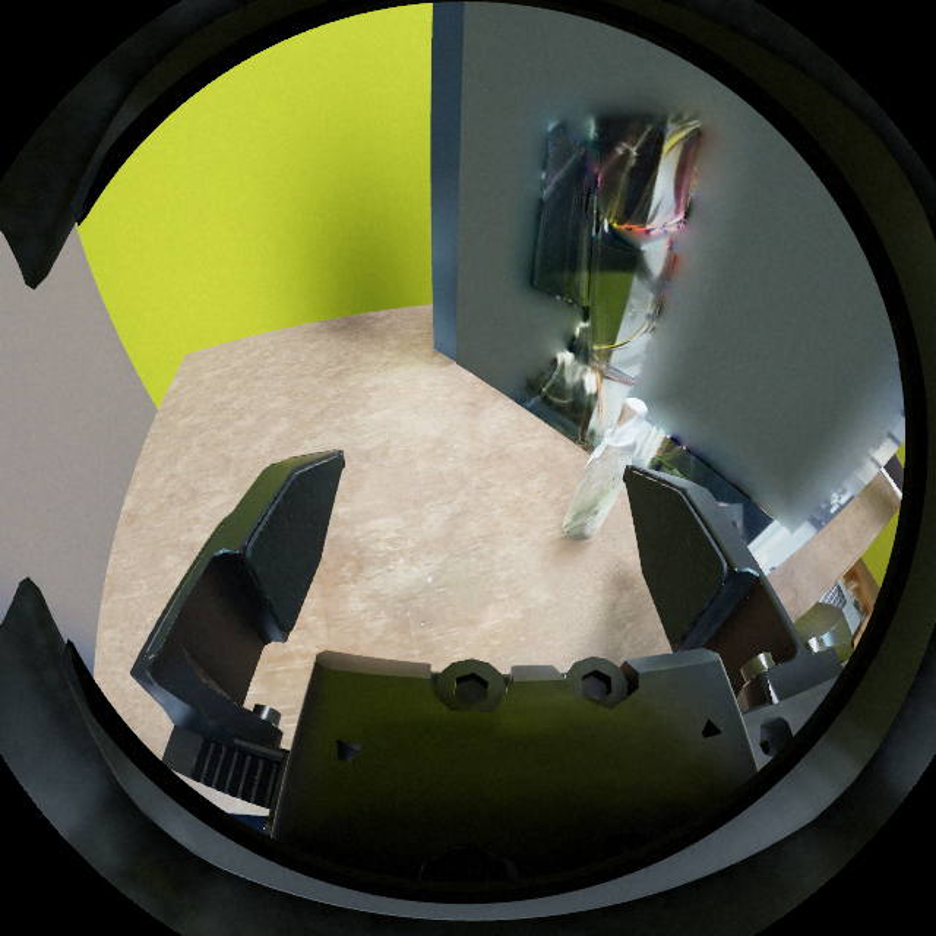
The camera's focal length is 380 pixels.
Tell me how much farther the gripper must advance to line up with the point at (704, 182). 12.2 cm along the approach axis.
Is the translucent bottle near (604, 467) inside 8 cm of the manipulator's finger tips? Nope.
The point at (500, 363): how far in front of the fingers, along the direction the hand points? 28.0 cm ahead.
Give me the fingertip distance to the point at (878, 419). roughly 23.5 cm
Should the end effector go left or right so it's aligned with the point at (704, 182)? The point at (704, 182)? right.
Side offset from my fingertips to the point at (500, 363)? Should be 2.3 cm to the right.
